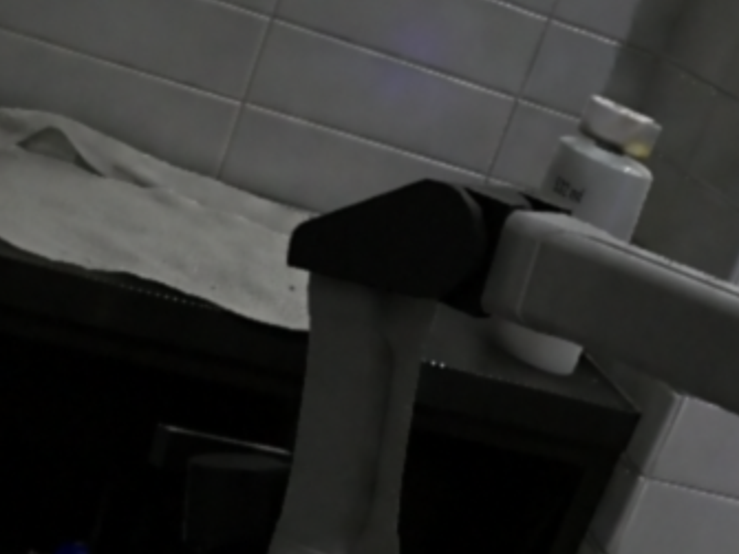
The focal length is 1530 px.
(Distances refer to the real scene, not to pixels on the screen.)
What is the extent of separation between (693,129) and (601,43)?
4.89 inches

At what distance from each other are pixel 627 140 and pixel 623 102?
17.1 centimetres

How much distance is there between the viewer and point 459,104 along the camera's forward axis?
131.9 cm

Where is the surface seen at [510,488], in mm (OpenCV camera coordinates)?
(126, 189, 1352)

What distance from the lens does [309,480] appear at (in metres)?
0.87

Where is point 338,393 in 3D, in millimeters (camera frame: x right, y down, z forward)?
(-17, 66, 856)

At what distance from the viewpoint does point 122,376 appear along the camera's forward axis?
1326 mm

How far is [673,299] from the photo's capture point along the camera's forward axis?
733mm

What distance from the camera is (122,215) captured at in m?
1.16

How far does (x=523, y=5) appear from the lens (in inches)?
51.21

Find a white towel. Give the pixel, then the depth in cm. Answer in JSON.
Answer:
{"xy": [243, 243], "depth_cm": 118.4}

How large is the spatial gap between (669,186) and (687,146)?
3.7 cm

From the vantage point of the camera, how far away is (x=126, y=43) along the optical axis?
123.4cm

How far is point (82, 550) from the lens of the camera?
3.766 ft
